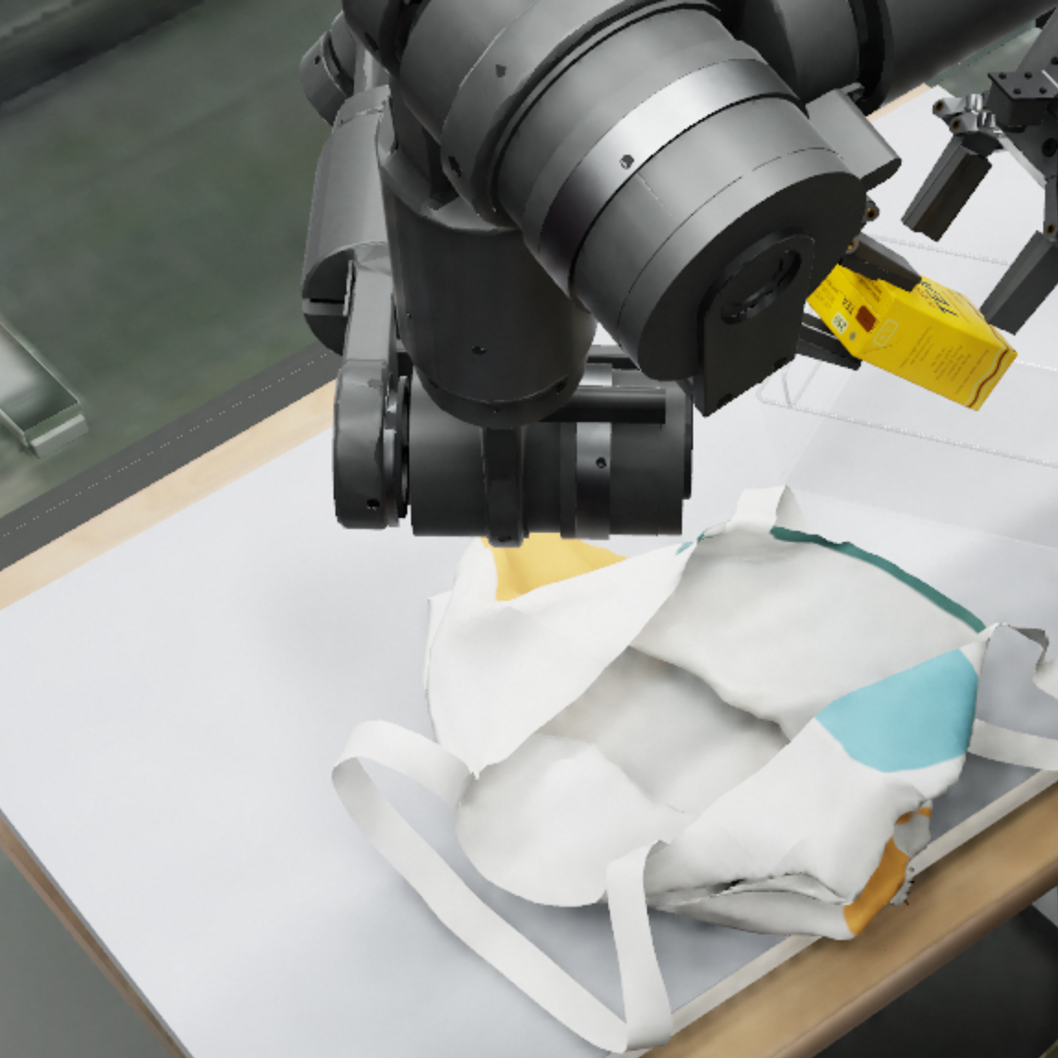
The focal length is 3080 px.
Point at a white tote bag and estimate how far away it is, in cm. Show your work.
Location: (706, 695)
Edge pixels: (475, 952), (873, 555)
Span in pixels = √((873 − 475)² + (952 − 555)²) = 562 px
Real span ≈ 31.4 cm
Distance from the camera = focal length × real span / span in pixels = 3080 × 31.4 / 562 = 172.1 cm
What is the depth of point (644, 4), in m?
0.867
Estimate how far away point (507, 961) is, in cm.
160.5
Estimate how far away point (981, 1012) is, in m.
2.367
